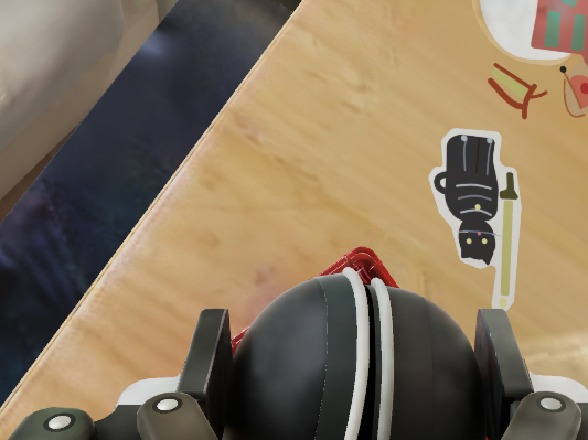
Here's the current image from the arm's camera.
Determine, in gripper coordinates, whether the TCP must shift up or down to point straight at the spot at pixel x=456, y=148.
down
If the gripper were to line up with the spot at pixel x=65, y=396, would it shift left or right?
left
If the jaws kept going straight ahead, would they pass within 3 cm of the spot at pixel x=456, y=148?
No.
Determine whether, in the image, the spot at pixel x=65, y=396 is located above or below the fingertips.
Below.
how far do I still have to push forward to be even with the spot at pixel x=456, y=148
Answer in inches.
9.0
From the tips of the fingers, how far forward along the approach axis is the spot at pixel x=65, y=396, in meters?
0.133
